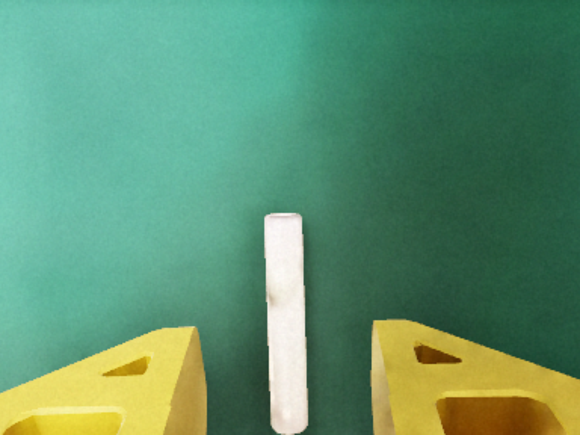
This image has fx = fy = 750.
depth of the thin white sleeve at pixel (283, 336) Approximately 0.112 m.
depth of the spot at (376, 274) Approximately 0.117 m.
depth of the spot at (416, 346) Approximately 0.084 m.
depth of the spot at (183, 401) Approximately 0.081 m.
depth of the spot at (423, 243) Approximately 0.116 m.
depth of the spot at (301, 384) Approximately 0.113 m.
